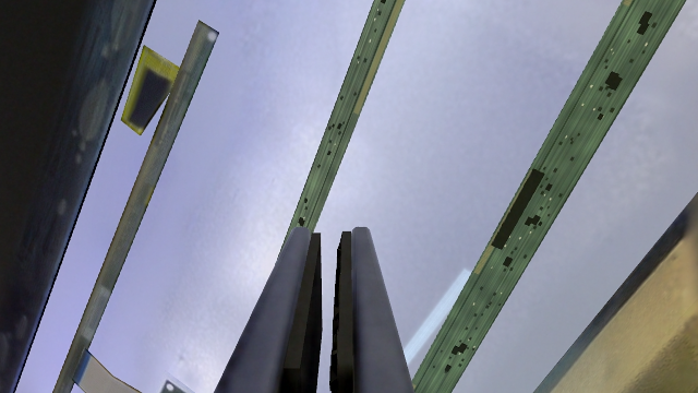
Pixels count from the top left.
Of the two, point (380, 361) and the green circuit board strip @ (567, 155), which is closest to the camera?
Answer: point (380, 361)
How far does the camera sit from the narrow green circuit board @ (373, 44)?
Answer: roughly 209 millimeters
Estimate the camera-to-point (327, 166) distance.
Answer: roughly 229 millimeters
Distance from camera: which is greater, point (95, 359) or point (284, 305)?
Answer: point (95, 359)
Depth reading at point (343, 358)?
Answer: roughly 63 millimeters
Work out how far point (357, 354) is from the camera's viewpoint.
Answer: roughly 64 millimeters
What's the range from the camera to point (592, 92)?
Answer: roughly 192 millimeters
